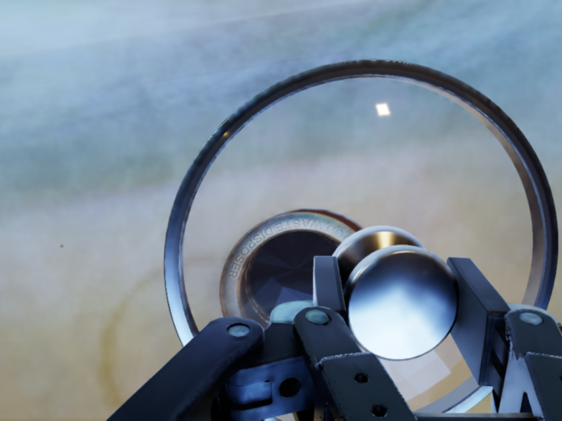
Looking at the spot at x=294, y=393 and the spot at x=384, y=392, the one further back is the spot at x=294, y=393.
The camera sees the spot at x=455, y=418 at a depth of 3.7 inches.
The camera is separated from the spot at x=512, y=339 by 4.5 inches.
The distance from the camera to the spot at x=364, y=362 is 3.9 inches.
Checking the spot at x=548, y=362 against the spot at x=437, y=274, the farther from the camera turns out to be the spot at x=437, y=274.
Going straight from the spot at x=294, y=393 to the spot at x=364, y=362 covers 1.1 inches.
